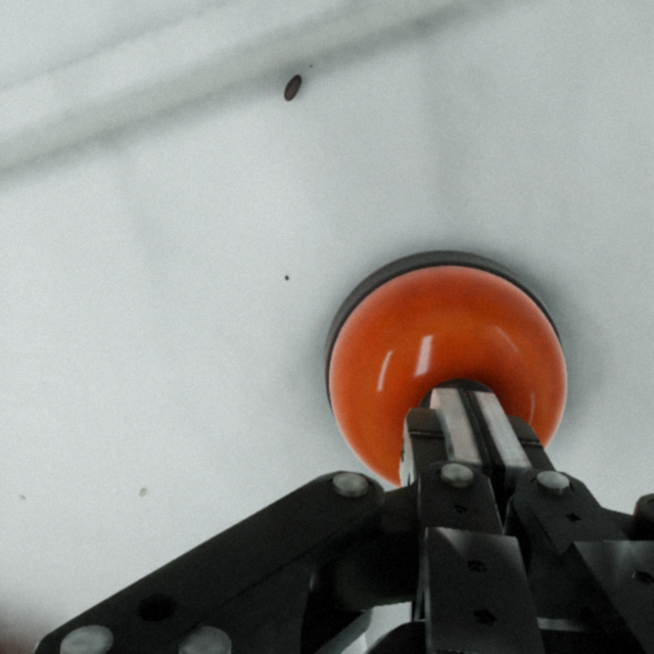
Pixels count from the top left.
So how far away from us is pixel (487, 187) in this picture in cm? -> Approximately 20.7 cm
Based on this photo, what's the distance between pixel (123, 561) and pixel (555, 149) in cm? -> Approximately 19.1 cm
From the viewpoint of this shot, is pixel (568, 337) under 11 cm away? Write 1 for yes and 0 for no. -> 0
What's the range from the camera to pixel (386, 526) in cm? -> Approximately 11.6 cm
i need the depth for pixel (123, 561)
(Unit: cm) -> Approximately 24.8 cm
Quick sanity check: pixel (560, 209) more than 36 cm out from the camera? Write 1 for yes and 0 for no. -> 0
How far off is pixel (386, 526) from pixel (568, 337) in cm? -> Approximately 12.5 cm
